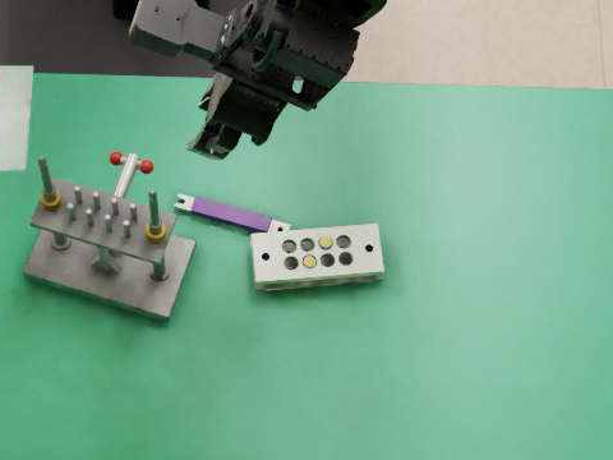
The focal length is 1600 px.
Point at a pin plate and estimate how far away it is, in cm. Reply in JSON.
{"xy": [92, 215], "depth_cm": 170.4}
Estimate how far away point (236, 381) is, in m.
1.804
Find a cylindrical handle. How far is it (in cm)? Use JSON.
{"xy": [130, 165], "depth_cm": 178.2}
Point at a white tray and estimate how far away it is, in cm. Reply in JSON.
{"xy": [369, 266], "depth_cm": 183.1}
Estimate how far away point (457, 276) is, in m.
1.866
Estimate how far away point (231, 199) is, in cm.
189.0
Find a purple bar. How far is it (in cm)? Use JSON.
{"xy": [211, 210], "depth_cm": 187.0}
